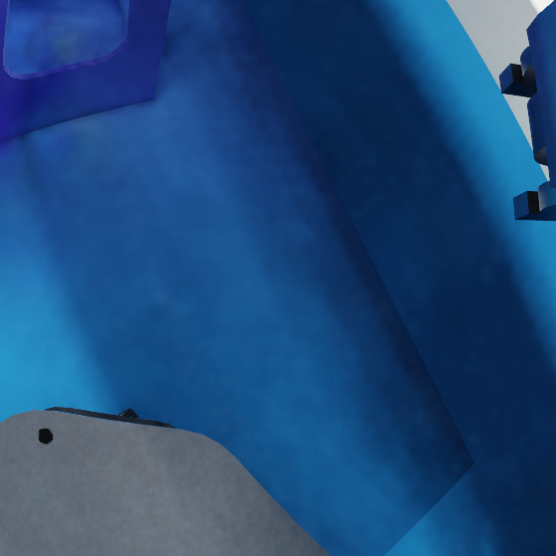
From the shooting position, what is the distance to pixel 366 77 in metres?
1.12

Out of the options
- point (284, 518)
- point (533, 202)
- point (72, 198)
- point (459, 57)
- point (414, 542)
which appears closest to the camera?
point (533, 202)

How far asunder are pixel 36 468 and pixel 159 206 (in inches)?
22.94

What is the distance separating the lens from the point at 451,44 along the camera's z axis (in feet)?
4.42

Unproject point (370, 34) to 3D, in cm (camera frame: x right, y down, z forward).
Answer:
(23.7, -71.6, 117.6)

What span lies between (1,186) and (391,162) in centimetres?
86.9

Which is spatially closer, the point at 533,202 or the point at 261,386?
the point at 533,202

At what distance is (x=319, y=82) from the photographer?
1.04 meters

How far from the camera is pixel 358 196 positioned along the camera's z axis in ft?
3.29

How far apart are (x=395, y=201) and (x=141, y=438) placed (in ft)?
2.84

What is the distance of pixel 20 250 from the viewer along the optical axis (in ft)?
2.27

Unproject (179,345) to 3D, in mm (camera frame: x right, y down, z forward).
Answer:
(-172, 114, 766)

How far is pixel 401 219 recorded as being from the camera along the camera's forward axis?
103.8 cm

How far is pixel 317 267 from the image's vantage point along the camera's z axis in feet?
3.00

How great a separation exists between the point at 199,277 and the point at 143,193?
0.608ft

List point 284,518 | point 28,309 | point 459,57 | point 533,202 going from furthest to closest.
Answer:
point 459,57 → point 28,309 → point 284,518 → point 533,202

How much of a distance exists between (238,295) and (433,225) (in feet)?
1.79

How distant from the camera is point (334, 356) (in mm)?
877

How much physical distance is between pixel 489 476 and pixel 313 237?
28.44 inches

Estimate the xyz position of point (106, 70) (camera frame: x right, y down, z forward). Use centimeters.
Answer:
(-31.4, -35.0, 70.1)

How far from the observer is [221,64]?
94.1 centimetres

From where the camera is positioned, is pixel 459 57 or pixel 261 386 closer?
pixel 261 386

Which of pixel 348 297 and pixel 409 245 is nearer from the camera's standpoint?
pixel 348 297
